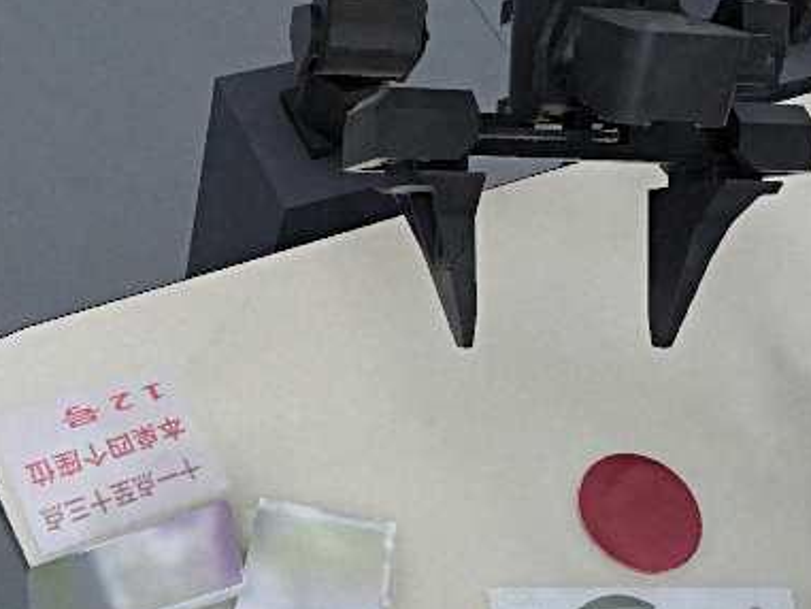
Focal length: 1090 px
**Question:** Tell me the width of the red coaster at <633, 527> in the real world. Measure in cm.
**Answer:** ~8.9 cm.

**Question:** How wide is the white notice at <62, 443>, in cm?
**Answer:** ~12.7 cm.

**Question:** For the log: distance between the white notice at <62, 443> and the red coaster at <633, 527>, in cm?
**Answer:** ~38.7 cm.

